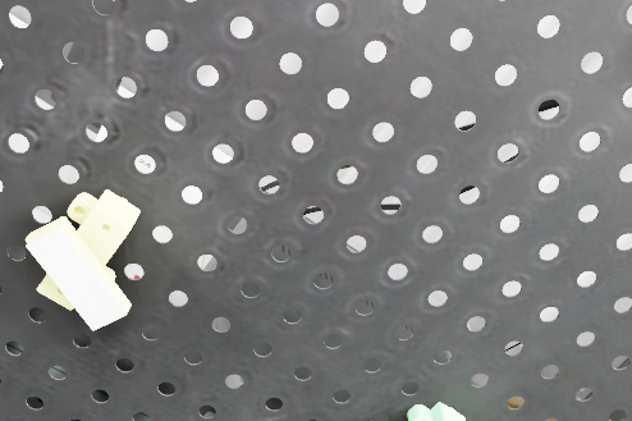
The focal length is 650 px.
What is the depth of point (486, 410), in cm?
21.6
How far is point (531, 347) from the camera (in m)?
0.21
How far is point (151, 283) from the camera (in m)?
0.20
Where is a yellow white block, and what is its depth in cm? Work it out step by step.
Position in the image: (99, 300)
Edges: (42, 226), (112, 320)
Span in pixels = sqrt((112 - 42)^2 + (320 - 226)^2) = 117 px
Actual span ≈ 3.3 cm
Depth = focal length * actual span / span in pixels = 650 * 3.3 / 117 = 18.3 cm
